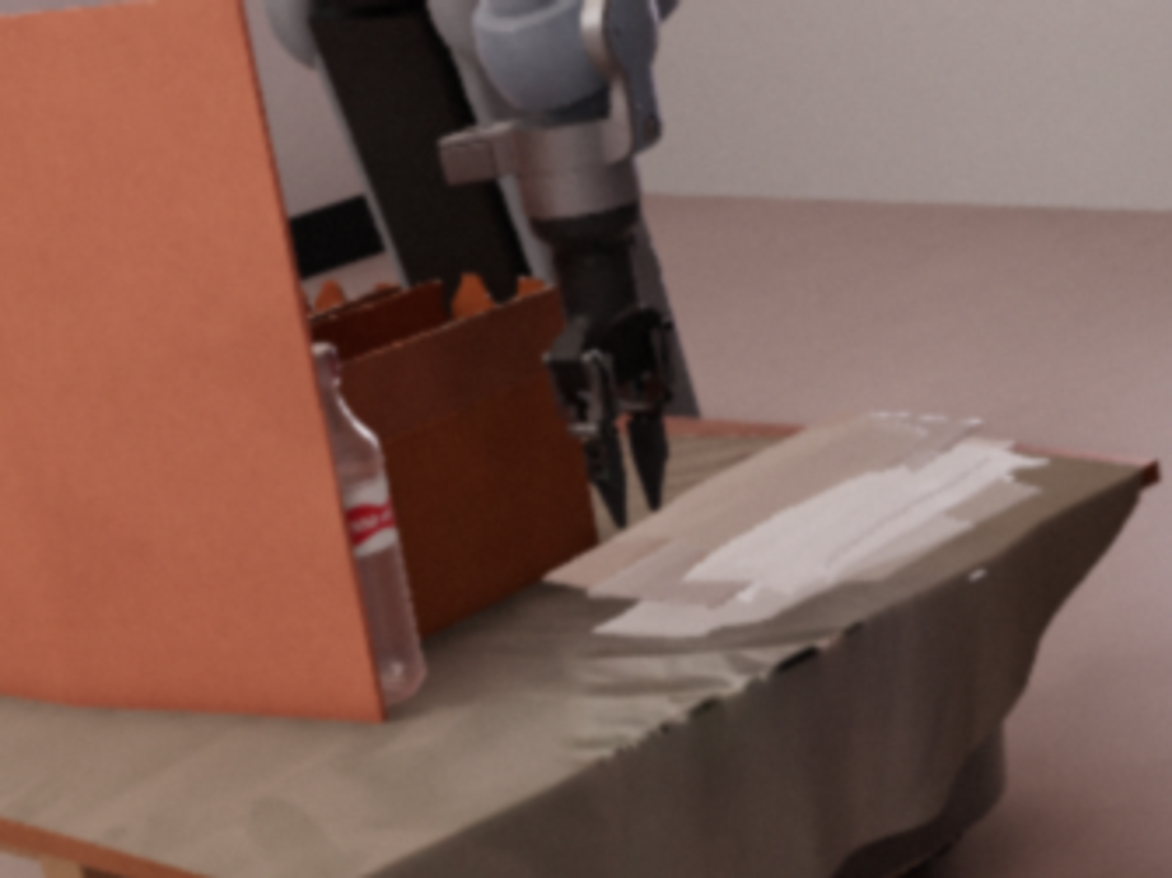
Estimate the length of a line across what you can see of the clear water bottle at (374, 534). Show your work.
Real size ≈ 17.7 cm
Opposite edges: (348, 409), (408, 695)
Size in pixels = √((408 − 348)² + (695 − 409)²) = 292 px
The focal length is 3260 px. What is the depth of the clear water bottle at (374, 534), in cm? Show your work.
Distance = focal length × real size ÷ size in pixels = 3260 × 17.7 ÷ 292 = 197.6 cm
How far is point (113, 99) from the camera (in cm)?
188.4
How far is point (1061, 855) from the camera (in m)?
2.924
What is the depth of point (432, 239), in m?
2.694
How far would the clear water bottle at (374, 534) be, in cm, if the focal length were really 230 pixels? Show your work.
Distance = focal length × real size ÷ size in pixels = 230 × 17.7 ÷ 292 = 13.9 cm
